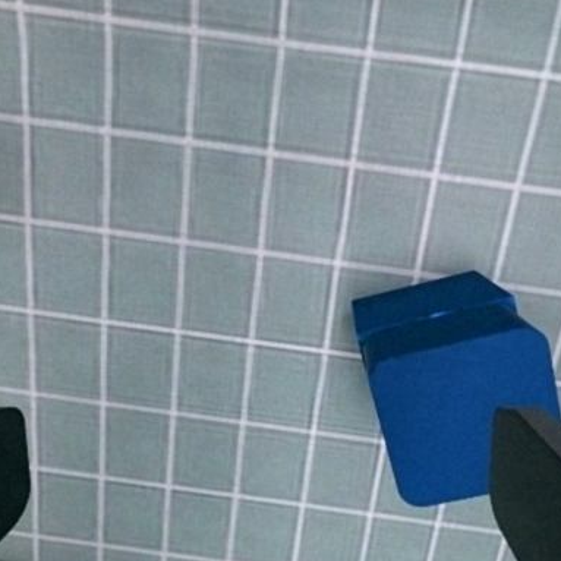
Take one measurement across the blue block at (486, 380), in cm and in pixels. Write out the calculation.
Real span ≈ 6.0 cm
Opposite edges: (375, 408), (552, 364)
Span in the image = sqrt((552 - 375)^2 + (408 - 364)^2) = 182 px
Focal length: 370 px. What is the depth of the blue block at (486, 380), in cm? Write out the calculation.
Depth = focal length * real span / span in the image = 370 * 6.0 / 182 = 12.2 cm
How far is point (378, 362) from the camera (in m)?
0.123
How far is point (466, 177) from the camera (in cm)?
17.0
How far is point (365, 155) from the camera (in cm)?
16.9
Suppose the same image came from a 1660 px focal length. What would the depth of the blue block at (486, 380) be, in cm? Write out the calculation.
Depth = focal length * real span / span in the image = 1660 * 6.0 / 182 = 54.7 cm
